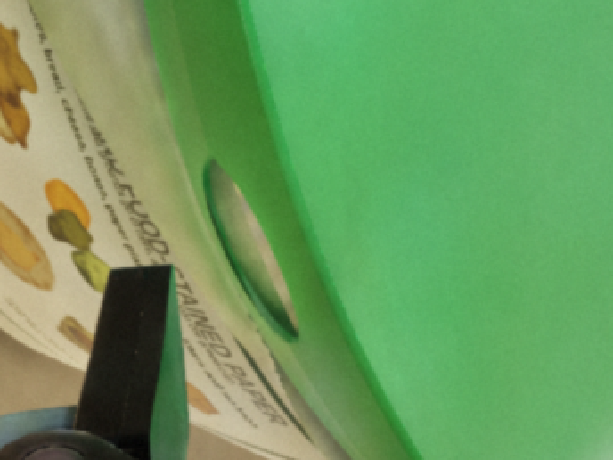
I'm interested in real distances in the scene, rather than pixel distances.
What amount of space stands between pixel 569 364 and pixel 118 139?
10.1 cm

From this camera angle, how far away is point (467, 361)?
27.1 centimetres

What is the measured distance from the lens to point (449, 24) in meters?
0.249

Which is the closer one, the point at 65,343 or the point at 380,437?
the point at 380,437

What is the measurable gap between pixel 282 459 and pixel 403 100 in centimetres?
15.0

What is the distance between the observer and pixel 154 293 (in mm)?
145

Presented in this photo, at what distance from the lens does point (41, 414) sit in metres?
0.130

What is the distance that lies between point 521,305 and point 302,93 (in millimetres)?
67

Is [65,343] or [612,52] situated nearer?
[612,52]

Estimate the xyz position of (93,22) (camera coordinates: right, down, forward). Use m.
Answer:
(-0.040, -0.039, 0.267)

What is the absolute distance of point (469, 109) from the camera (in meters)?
0.255

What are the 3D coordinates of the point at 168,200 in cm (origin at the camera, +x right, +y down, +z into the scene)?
(-2.8, -0.6, 28.3)

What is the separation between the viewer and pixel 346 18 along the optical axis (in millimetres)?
238

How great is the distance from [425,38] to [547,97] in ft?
0.101

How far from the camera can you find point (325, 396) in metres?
0.280

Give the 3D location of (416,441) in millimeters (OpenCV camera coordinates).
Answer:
(21, 40, 270)

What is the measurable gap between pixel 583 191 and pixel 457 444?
5.5cm

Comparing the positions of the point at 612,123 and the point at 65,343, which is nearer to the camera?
the point at 612,123

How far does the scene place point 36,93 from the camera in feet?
1.025

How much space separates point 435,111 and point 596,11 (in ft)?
0.131

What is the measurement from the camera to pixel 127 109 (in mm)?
275
